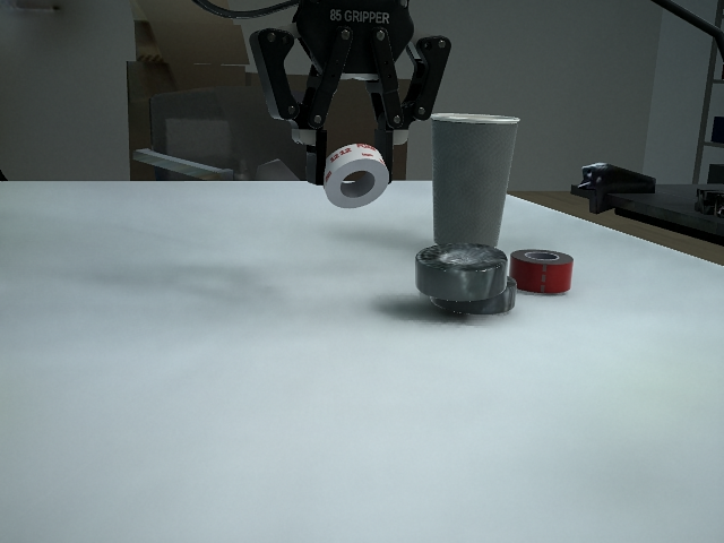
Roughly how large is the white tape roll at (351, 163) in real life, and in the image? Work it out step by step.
True size: about 4.5 cm
Edge pixels: (324, 190), (383, 161)
Size in pixels = sqrt((383 - 324)^2 + (190 - 161)^2) = 66 px
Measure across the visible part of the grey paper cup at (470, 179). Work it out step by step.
True size: about 7.3 cm
Edge pixels: (432, 178), (507, 181)
Size in pixels = sqrt((507 - 432)^2 + (181 - 178)^2) = 75 px
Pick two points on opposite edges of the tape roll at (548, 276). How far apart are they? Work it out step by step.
True size: about 5.2 cm
Edge pixels: (509, 268), (572, 274)
Size in pixels = sqrt((572 - 509)^2 + (274 - 268)^2) = 63 px
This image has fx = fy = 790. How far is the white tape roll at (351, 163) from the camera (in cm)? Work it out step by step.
Depth = focal length * true size / size in pixels = 790 * 4.5 / 66 = 53.9 cm
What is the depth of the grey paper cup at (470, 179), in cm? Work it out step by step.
Depth = focal length * true size / size in pixels = 790 * 7.3 / 75 = 76.9 cm
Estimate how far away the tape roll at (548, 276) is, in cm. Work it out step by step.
Depth = focal length * true size / size in pixels = 790 * 5.2 / 63 = 65.2 cm
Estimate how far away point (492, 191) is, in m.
0.756
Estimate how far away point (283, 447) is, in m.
0.374
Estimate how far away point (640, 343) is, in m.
0.545
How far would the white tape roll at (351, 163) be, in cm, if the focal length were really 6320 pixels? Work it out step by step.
Depth = focal length * true size / size in pixels = 6320 * 4.5 / 66 = 430.9 cm
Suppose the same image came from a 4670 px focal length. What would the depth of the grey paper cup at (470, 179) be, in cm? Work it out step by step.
Depth = focal length * true size / size in pixels = 4670 * 7.3 / 75 = 454.5 cm
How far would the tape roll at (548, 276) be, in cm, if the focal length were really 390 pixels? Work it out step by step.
Depth = focal length * true size / size in pixels = 390 * 5.2 / 63 = 32.2 cm
